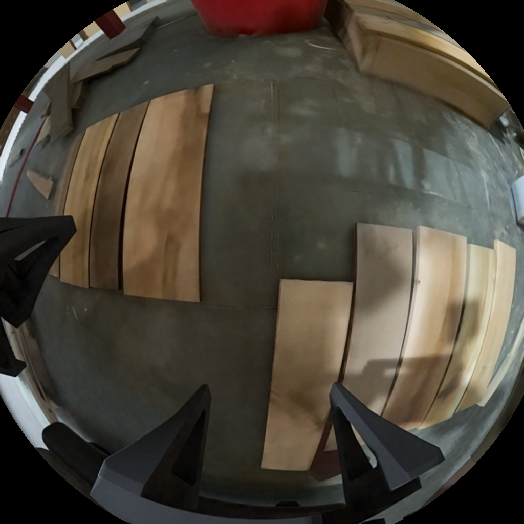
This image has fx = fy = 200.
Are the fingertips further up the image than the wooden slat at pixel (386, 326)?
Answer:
no
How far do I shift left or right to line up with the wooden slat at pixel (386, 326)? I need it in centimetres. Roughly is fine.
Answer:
right: 9
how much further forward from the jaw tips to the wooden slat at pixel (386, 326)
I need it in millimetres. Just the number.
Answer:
38
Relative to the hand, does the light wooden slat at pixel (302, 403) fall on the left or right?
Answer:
right
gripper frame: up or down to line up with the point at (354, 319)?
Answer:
up
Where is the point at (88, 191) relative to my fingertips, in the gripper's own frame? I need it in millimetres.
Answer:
left: 207, up: 132 and forward: 108
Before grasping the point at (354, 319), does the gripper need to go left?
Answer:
no
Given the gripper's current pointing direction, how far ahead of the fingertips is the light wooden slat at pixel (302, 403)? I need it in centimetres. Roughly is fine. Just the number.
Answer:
2
